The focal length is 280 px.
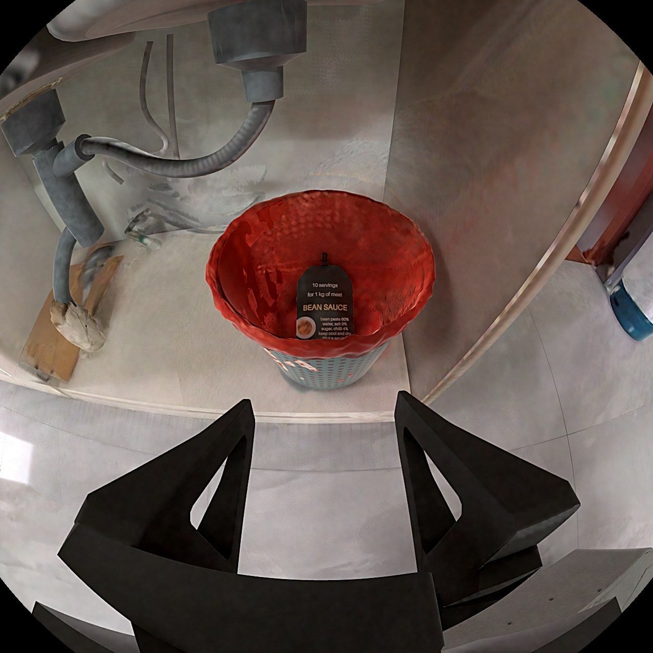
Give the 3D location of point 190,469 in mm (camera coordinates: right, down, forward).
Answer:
(-33, 34, 57)

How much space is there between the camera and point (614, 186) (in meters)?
0.56

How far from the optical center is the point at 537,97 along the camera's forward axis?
0.11 metres

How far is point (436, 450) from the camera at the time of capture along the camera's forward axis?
0.223 ft

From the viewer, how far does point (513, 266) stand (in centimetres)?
18.5

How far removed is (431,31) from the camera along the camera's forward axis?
214mm

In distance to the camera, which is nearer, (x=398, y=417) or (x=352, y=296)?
(x=398, y=417)

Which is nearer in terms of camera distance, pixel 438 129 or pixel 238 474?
pixel 238 474

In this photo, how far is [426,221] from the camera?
0.38 m

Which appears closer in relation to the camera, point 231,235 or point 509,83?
point 509,83

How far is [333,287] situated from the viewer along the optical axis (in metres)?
0.48

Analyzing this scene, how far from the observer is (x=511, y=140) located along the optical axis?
6.11 inches

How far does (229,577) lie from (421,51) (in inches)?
21.02

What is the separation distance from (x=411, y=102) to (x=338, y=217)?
0.812ft

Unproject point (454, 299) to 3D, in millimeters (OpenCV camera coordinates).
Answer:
(147, -31, 302)

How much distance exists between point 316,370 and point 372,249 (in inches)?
8.66

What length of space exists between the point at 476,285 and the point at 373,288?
9.94 inches

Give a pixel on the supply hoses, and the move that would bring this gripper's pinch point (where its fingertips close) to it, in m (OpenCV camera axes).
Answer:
(146,114), offset (-0.332, -0.425, 0.233)

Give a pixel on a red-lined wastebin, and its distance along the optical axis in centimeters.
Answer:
(280, 231), 43.2 centimeters
